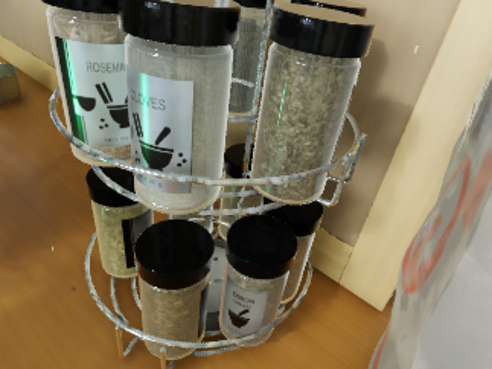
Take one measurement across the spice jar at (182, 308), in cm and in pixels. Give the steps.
Actual size ~ 3.9 cm
Edge pixels: (141, 311), (206, 307)
Size in pixels = sqrt((206 - 141)**2 + (311 - 307)**2) = 65 px
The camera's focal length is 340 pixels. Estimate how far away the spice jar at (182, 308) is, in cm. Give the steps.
Distance from the camera = focal length * actual size / size in pixels = 340 * 3.9 / 65 = 20.4 cm
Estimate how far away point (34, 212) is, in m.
0.347
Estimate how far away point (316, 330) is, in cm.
28.3
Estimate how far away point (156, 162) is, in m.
0.143
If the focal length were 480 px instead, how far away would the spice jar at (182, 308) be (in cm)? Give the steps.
Distance from the camera = focal length * actual size / size in pixels = 480 * 3.9 / 65 = 28.8 cm
